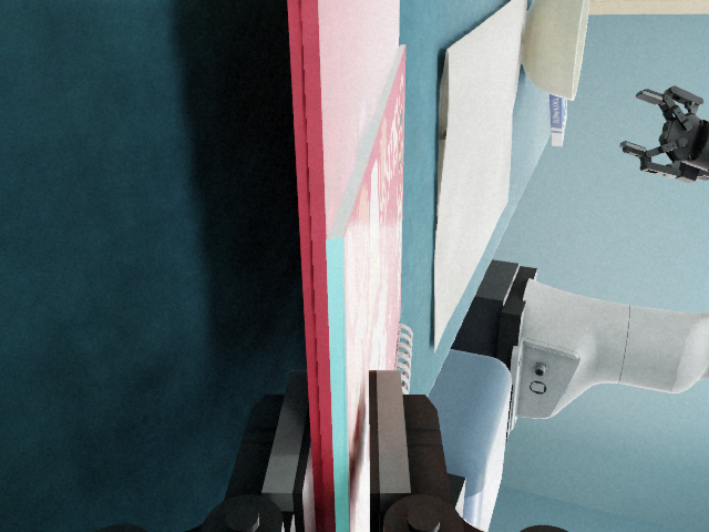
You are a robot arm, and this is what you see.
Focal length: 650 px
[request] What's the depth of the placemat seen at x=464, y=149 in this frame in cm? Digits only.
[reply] 45.2
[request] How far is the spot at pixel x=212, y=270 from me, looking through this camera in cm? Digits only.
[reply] 18.2
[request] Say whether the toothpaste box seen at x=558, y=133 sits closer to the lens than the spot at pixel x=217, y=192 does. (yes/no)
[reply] no
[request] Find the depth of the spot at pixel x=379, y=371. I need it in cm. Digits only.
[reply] 13.5
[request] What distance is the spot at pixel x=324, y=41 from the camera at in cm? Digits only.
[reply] 8.8
